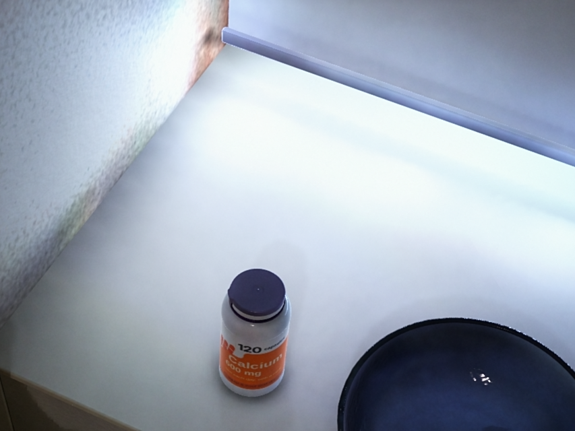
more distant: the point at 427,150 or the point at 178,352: The point at 427,150
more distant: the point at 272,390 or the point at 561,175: The point at 561,175
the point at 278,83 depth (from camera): 102.2 cm
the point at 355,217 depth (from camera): 91.5 cm
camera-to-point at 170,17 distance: 90.3 cm
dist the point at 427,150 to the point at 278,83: 16.3 cm
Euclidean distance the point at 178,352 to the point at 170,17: 29.1 cm
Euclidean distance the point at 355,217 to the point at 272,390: 19.0 cm
